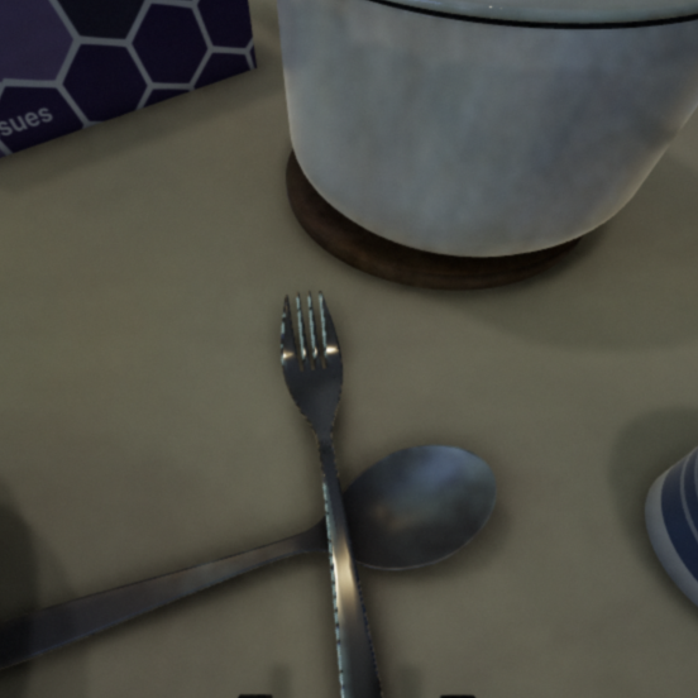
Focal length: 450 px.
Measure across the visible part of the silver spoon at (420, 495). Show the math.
True span ≈ 4.0 cm
Opposite edges: (410, 447), (434, 562)
Span in pixels = sqrt((434 - 410)^2 + (562 - 447)^2) = 117 px
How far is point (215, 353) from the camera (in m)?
0.216
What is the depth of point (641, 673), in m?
0.146
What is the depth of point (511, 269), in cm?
23.1
